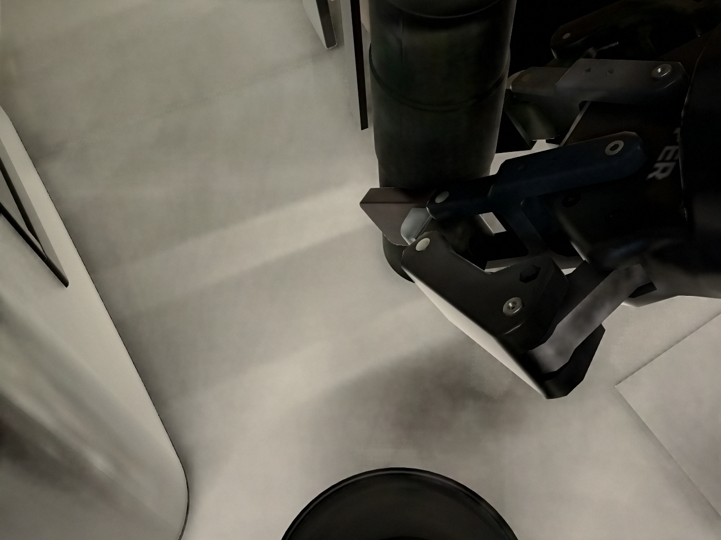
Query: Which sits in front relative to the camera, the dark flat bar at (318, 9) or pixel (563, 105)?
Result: pixel (563, 105)
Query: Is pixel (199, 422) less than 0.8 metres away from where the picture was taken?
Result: yes
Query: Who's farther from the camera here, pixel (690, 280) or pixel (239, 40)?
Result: pixel (239, 40)
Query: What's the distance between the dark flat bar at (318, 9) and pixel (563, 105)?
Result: about 0.145 metres
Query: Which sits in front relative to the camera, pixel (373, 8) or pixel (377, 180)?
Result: pixel (373, 8)
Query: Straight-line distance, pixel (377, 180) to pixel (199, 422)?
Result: about 0.121 metres
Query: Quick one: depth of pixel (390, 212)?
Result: about 0.281 metres
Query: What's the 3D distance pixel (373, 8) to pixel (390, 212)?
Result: about 0.081 metres
